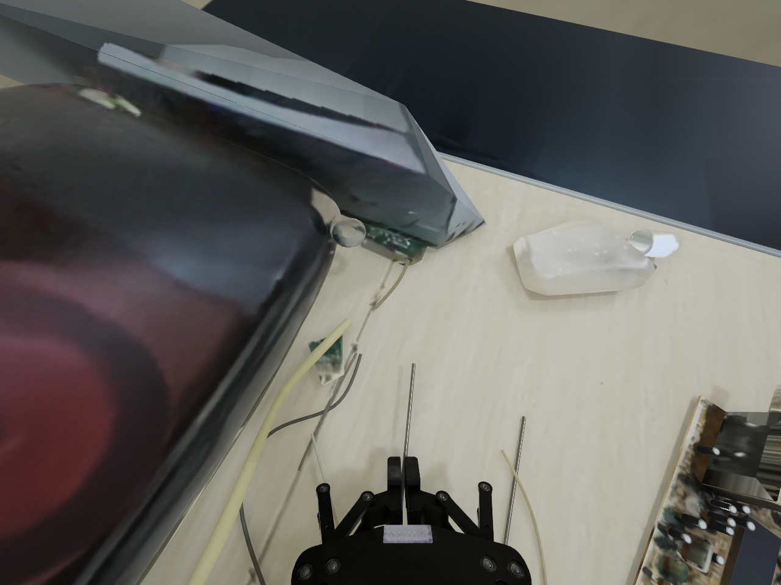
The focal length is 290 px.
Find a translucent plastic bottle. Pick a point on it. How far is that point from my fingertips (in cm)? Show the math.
Where the fingertips would meet: at (402, 466), depth ≈ 17.7 cm
Translucent plastic bottle: at (562, 253), depth ≈ 23.7 cm
Ahead = object depth − fingertip depth = 23.7 − 17.7 = 6.0 cm
Right of the fingertips ≈ 13.5 cm
Down from the fingertips ≈ -14.0 cm
Straight-line distance = √(ahead² + right² + down²) = √(6.0² + 13.5² + (-14.0)²) = 20.4 cm
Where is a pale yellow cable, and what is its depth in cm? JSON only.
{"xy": [222, 533], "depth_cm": 14.4}
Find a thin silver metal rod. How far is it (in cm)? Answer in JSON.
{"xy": [406, 453], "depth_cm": 17.8}
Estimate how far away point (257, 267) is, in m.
0.16
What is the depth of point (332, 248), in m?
0.21
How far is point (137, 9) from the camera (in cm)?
21.7
